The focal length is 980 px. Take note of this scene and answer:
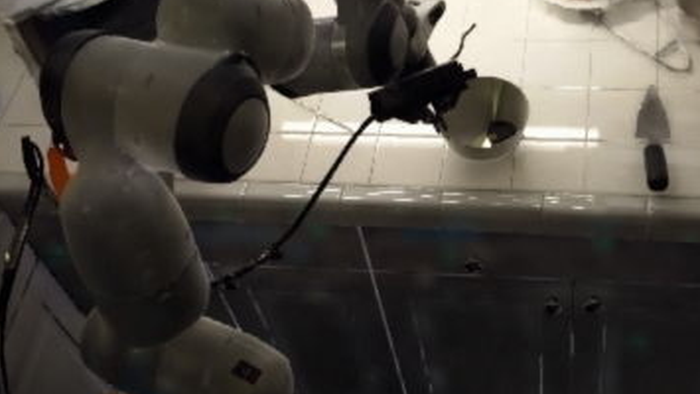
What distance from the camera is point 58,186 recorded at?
3.083ft

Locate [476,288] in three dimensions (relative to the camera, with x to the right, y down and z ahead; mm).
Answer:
(217, 158, 1675)

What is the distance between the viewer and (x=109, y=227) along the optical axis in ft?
2.850

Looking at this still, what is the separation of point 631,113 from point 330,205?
19.67 inches

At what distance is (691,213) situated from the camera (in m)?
1.403

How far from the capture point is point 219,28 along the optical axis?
91.2cm

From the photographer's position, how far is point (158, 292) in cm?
92.8

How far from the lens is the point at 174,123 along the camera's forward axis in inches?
33.49

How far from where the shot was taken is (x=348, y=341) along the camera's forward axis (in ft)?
6.259

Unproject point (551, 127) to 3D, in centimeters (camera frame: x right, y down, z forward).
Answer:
(32.0, -11.1, 154.9)

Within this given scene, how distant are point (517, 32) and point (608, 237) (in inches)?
16.78

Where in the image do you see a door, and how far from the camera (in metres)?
(493, 339), 1.808 metres

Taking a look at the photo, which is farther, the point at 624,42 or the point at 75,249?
the point at 624,42

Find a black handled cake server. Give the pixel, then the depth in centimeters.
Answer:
(651,113), 152.0 centimeters

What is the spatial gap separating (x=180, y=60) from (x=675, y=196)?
33.25 inches

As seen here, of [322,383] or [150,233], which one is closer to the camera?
[150,233]

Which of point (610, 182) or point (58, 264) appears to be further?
point (58, 264)

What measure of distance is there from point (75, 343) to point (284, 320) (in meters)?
0.425

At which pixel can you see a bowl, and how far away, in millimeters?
(515, 109), 1519 millimeters

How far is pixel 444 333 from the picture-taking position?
182.0cm
